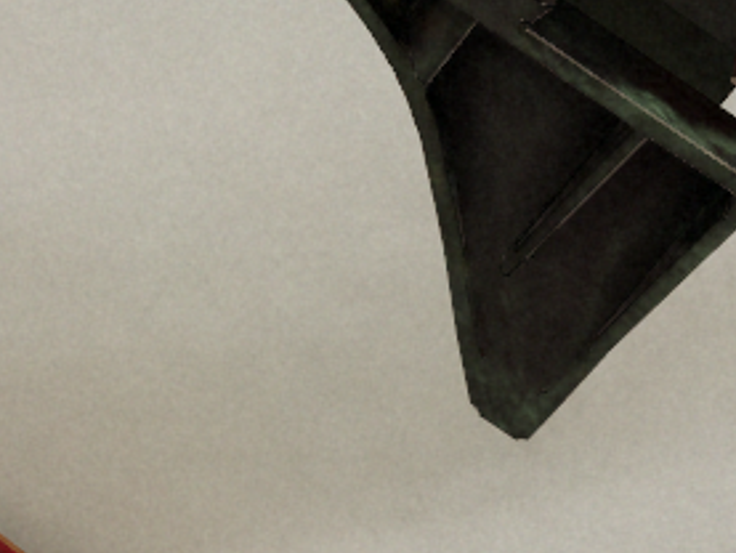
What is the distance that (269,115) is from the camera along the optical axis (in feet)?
3.652

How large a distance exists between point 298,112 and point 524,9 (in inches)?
11.34

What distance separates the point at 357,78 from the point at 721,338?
0.391 feet

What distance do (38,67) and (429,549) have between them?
0.179 meters

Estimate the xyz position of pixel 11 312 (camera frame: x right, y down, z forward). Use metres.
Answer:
(-0.078, 0.008, 1.070)

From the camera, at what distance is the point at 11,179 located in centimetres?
110.1

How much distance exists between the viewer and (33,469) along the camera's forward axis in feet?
3.397

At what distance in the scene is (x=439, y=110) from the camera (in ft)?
2.808

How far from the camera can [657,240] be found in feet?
2.845

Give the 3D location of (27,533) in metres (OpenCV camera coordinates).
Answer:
(-0.071, 0.054, 1.022)

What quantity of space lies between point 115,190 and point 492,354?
9.10 inches

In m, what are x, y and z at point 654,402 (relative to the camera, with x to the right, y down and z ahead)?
(0.062, 0.027, 1.042)

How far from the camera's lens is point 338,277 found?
1.074 m

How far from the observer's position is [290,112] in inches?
43.84

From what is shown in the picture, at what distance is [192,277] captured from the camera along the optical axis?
1076 mm

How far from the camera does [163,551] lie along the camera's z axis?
101.7 cm

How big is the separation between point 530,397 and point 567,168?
0.157 ft
